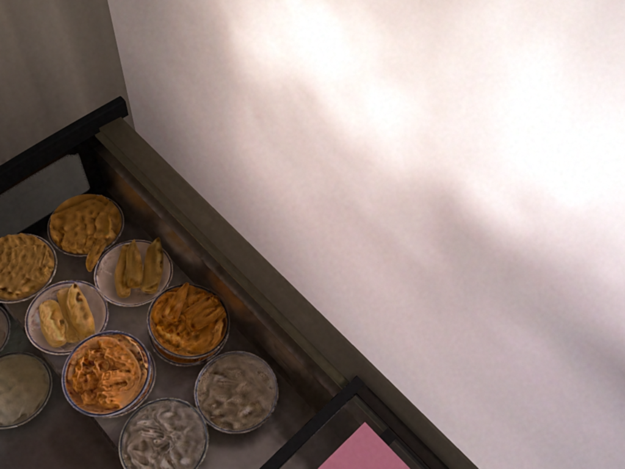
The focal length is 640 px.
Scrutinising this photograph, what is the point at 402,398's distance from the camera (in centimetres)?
92.0

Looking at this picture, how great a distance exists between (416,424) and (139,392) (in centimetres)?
42.9

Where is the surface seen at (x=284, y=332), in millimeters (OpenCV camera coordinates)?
(-45, 156, 1021)

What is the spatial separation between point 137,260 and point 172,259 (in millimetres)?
94

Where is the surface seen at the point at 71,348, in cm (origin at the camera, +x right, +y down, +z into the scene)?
(-41.3, 19.5, 109.5)

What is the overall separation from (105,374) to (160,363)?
4.96 inches

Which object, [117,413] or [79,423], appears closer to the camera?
[117,413]

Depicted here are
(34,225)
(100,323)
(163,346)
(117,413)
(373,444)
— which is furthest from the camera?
(34,225)

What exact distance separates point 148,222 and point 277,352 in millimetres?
360

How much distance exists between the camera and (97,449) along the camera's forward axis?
3.671 ft

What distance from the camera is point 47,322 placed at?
1.074 m

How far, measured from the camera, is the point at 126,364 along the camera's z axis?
39.85 inches

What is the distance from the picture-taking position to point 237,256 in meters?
1.023

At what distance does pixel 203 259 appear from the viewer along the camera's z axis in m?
1.079

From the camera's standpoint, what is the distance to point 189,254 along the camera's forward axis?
1111 millimetres

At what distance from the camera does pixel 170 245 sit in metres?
1.172

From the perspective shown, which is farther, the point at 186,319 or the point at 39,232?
the point at 39,232

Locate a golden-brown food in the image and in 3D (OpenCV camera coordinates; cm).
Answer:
[99, 228], at (-39.5, -1.2, 118.5)
